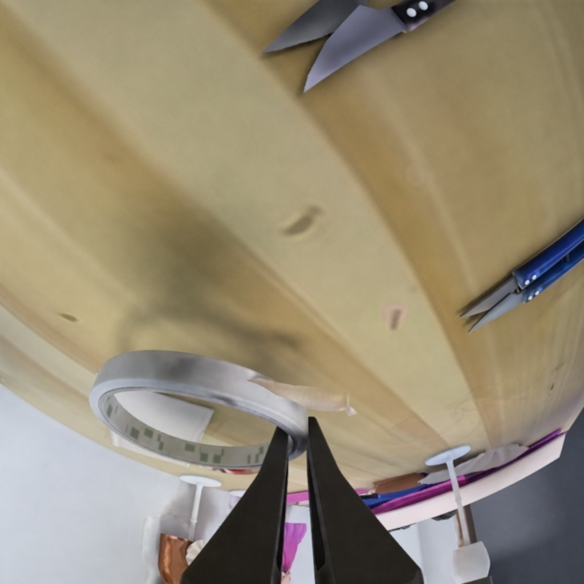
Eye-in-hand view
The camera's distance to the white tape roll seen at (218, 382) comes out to eight centimetres.
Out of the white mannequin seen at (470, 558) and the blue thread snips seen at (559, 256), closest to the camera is the blue thread snips.
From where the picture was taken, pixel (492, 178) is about nine centimetres away.
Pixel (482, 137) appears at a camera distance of eight centimetres.
